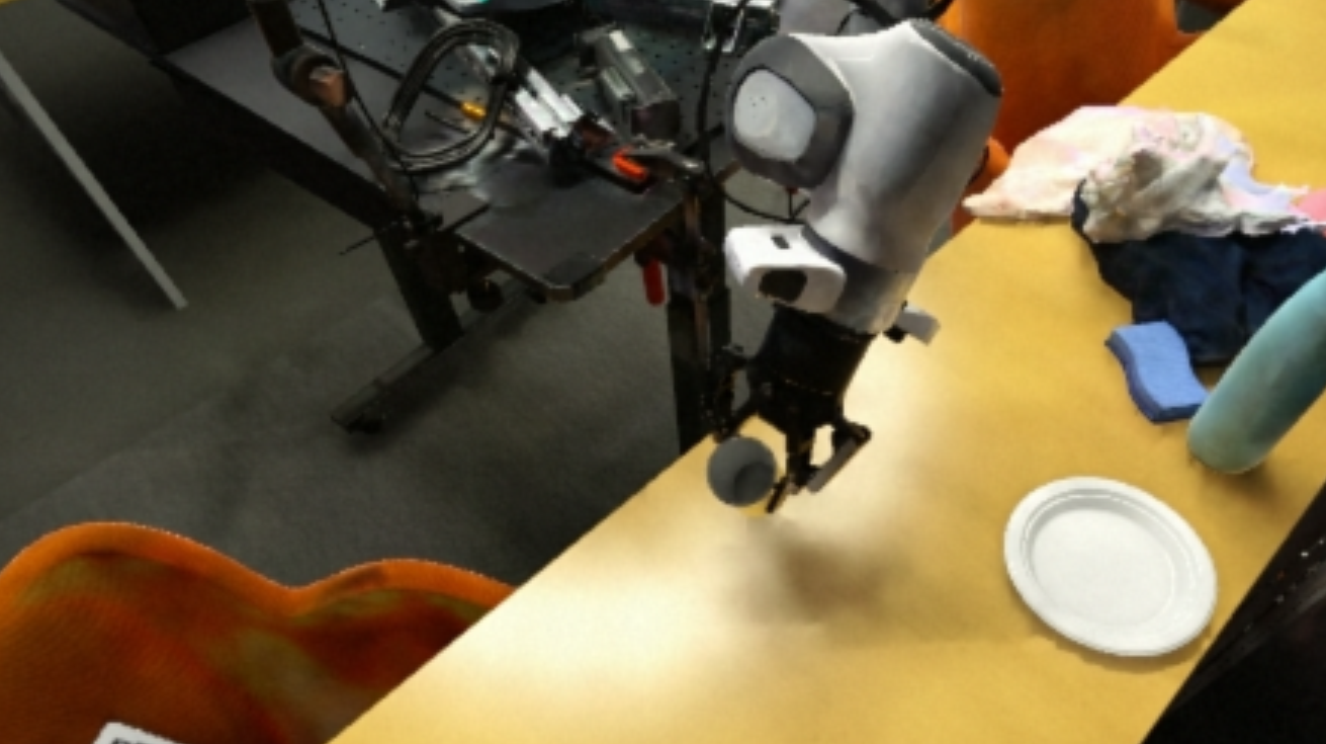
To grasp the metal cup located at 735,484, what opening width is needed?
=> 60 millimetres.
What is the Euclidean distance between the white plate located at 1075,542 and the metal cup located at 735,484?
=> 312 millimetres.
